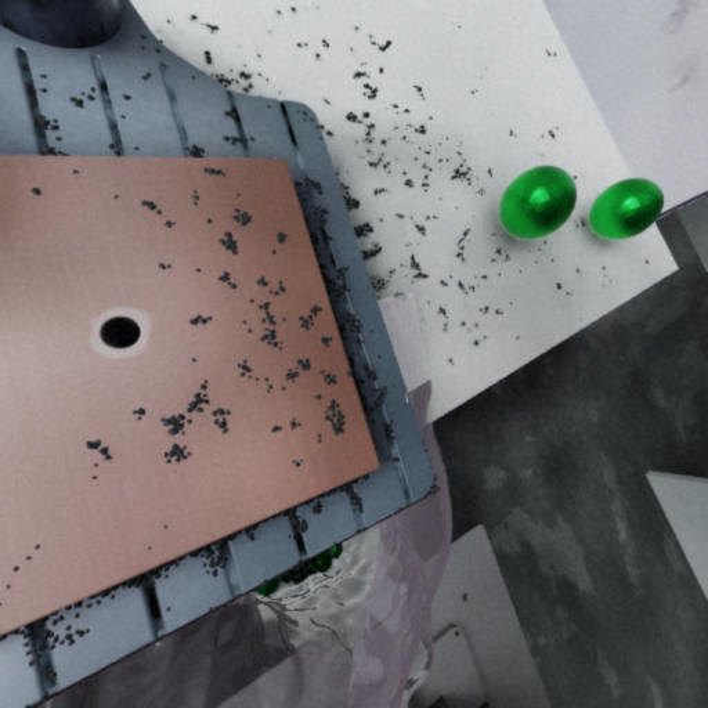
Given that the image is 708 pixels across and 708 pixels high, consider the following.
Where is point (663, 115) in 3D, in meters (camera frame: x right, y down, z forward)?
(0.830, -0.641, 0.799)

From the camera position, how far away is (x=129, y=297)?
80mm

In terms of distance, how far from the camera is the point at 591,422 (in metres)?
1.14

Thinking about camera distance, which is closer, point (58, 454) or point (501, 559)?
point (58, 454)

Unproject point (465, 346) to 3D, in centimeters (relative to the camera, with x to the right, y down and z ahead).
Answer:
(5.9, -0.4, 15.9)

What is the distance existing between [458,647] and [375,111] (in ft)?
2.34

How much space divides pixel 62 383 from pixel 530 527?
1216 millimetres

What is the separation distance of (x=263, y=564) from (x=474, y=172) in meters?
0.23

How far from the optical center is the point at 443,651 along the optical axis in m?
0.48

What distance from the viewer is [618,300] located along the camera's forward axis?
21.5cm

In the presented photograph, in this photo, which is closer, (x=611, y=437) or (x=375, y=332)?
(x=375, y=332)

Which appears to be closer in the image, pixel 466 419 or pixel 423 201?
pixel 423 201

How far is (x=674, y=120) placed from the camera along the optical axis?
78.8cm

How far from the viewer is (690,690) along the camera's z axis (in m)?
1.05

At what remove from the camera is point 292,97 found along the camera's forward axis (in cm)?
15.2

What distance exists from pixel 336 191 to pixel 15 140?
0.324ft

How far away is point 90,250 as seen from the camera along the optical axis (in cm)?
7.9
